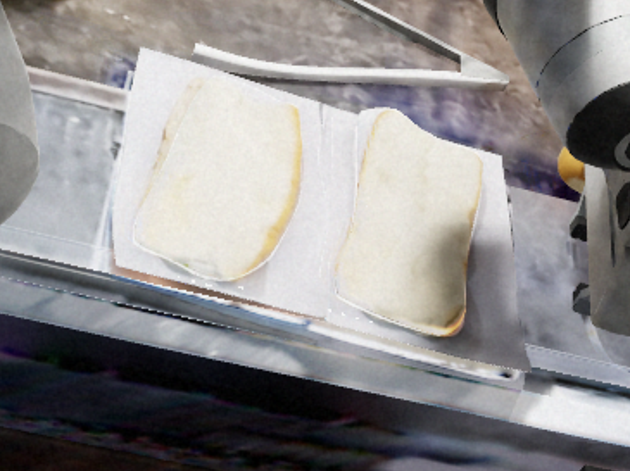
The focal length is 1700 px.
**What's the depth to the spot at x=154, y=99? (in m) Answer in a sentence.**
The camera sees the spot at x=154, y=99 at a depth of 1.29 meters.

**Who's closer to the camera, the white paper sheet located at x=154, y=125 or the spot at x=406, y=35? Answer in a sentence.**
Between the white paper sheet located at x=154, y=125 and the spot at x=406, y=35, the one closer to the camera is the white paper sheet located at x=154, y=125.

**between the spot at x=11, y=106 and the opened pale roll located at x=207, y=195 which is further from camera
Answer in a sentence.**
Measured from the camera, the farther of the spot at x=11, y=106 and the opened pale roll located at x=207, y=195 is the opened pale roll located at x=207, y=195.

